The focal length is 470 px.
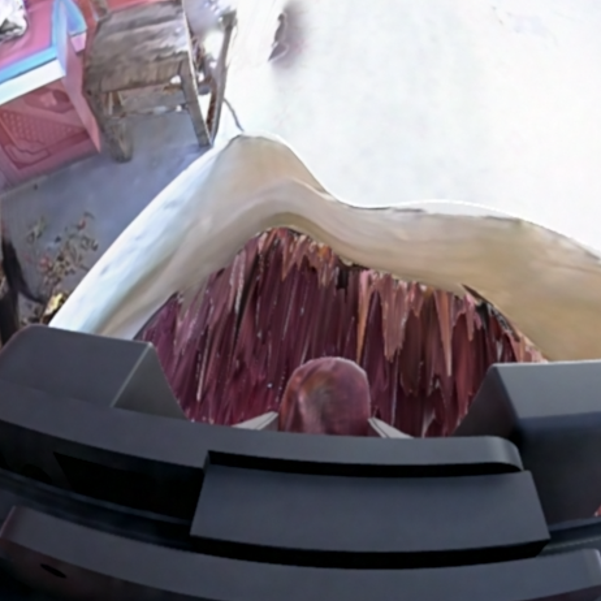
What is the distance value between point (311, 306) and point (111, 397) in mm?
335

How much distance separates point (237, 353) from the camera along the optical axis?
324 millimetres

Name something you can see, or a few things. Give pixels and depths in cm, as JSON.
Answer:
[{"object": "small wooden chair", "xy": [161, 47], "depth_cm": 101.7}]

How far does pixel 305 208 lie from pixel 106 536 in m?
0.32

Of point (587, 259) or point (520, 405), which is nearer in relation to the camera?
point (520, 405)

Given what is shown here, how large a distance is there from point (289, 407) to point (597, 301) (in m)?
0.19

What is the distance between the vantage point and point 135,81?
0.97 metres

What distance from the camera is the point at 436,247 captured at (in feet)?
0.87

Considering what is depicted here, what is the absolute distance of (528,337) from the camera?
35.0cm

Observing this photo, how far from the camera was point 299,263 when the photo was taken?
1.211 feet

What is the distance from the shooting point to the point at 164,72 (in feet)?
3.21

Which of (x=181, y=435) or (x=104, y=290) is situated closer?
(x=181, y=435)

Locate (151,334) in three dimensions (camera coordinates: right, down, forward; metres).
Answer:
(-0.110, 0.028, 0.334)

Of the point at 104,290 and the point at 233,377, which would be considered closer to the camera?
the point at 104,290

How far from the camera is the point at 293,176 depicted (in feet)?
1.00

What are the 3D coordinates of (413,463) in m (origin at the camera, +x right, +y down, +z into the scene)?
(0.009, 0.014, 0.038)

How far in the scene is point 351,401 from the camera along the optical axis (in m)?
0.15

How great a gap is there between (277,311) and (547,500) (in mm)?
307
